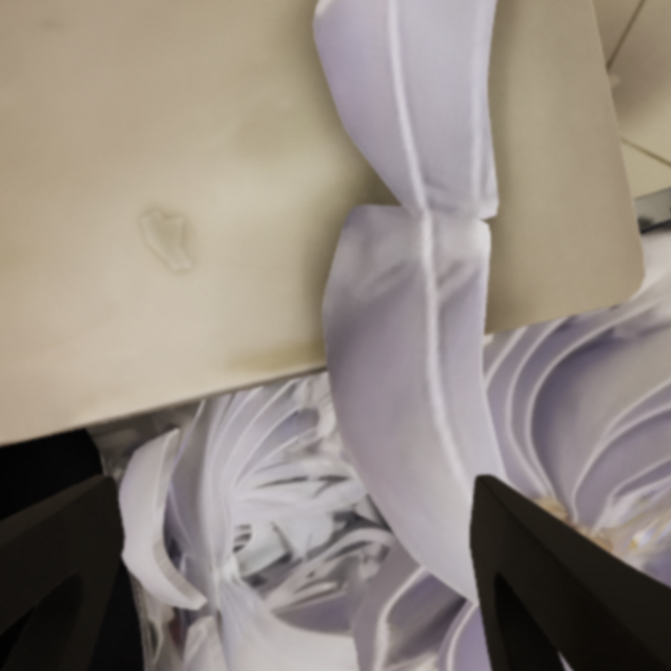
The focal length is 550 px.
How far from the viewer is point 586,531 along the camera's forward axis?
0.261 meters

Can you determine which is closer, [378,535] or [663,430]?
[663,430]

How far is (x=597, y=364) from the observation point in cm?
24.0

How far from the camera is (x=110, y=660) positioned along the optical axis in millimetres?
447

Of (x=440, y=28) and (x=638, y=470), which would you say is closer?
(x=440, y=28)

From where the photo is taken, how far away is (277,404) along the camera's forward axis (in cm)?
37.1

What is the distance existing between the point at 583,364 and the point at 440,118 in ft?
0.498

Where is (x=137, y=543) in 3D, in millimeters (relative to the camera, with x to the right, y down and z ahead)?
(-118, 124, 340)

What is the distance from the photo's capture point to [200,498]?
39.1 centimetres

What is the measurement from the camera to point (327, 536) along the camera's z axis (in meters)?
0.397

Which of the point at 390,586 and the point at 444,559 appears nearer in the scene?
the point at 444,559

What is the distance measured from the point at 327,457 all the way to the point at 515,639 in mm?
297

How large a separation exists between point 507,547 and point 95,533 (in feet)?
0.195

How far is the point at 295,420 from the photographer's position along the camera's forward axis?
1.202 ft

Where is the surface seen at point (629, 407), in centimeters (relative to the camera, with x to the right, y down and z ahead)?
(11.5, 2.8, 21.6)

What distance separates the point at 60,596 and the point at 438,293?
94 millimetres

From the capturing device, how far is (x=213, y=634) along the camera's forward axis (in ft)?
1.193
